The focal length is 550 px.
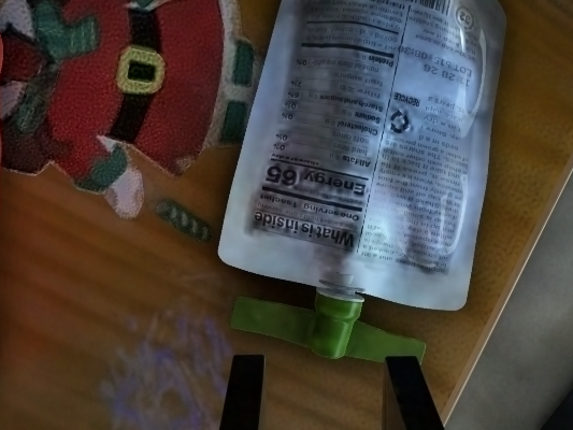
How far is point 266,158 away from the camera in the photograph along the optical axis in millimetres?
176

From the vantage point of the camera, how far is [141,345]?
18.1 centimetres

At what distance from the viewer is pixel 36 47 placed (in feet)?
0.58

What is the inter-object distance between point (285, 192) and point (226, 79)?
4.4cm

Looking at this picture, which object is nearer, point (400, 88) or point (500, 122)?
point (400, 88)

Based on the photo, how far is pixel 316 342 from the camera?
0.562ft

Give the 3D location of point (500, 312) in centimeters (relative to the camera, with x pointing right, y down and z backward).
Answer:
(7.4, 3.4, -18.8)

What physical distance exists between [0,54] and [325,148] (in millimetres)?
105

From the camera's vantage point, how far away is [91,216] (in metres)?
0.18

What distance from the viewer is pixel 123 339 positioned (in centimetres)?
18.1

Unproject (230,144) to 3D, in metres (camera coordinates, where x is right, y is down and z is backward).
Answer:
(-0.019, -0.024, -0.182)

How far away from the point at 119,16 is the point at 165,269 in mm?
84

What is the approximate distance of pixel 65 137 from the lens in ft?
0.59

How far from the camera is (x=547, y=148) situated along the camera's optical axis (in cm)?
18.8

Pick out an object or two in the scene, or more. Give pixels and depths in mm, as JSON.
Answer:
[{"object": "food pouch", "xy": [395, 173], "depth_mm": 168}]

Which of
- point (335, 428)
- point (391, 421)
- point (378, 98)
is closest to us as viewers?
point (391, 421)

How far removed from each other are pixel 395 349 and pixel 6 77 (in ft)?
0.51
